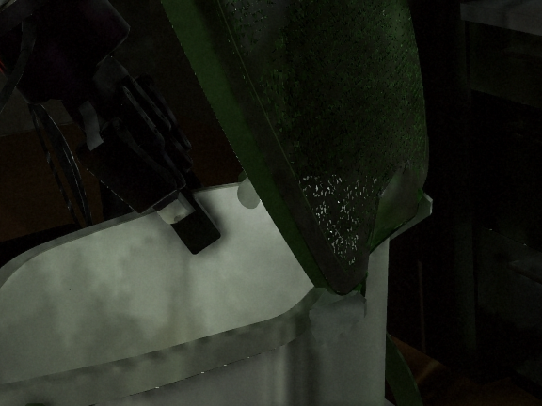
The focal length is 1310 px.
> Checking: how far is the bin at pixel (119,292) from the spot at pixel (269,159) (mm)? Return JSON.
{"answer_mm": 298}
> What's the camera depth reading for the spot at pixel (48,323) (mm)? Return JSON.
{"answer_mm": 717}
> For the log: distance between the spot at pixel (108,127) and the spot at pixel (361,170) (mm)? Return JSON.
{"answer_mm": 197}
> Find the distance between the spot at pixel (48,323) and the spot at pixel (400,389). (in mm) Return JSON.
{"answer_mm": 204}
